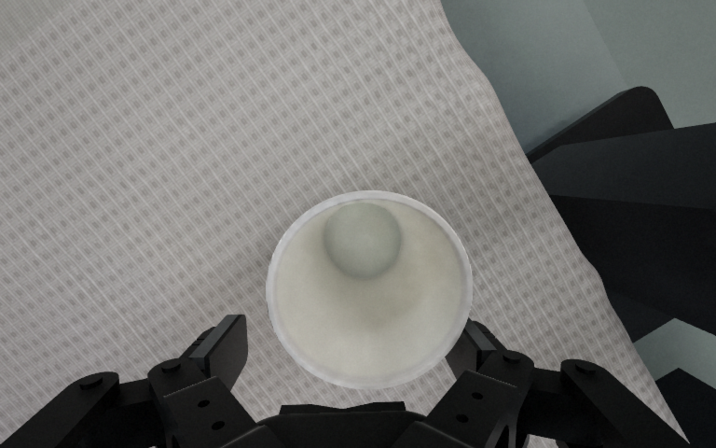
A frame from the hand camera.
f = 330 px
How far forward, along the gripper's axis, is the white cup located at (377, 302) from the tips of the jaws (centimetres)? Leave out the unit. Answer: 3.4
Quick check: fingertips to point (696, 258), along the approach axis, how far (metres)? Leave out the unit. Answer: 0.107
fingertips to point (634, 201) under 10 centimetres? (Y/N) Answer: N
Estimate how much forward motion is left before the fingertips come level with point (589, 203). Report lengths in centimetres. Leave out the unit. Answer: 20.0
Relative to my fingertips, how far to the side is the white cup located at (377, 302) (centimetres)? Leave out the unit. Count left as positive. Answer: -1.7
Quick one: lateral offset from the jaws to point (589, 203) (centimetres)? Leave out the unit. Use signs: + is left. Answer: -25.6
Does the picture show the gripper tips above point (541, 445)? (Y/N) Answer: Y
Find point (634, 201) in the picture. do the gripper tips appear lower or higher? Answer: lower
